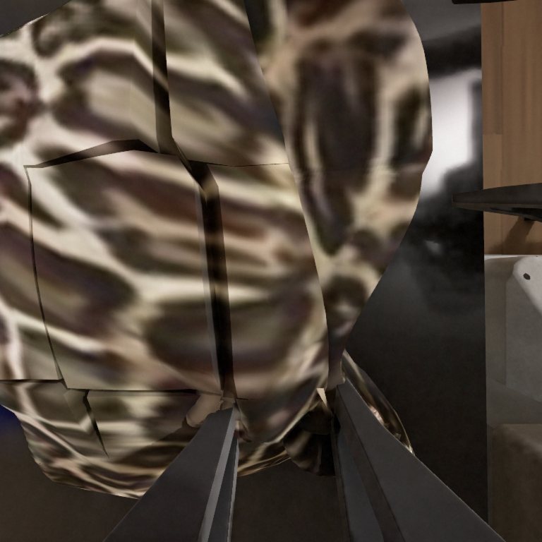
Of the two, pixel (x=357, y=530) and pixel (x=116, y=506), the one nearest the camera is pixel (x=357, y=530).
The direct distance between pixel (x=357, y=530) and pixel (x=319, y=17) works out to 13.1 cm.
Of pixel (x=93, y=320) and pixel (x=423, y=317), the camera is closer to pixel (x=93, y=320).
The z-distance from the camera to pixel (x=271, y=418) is 11.3 cm.
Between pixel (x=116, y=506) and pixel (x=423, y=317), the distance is 18.5 cm.
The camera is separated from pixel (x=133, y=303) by 9.7 cm.
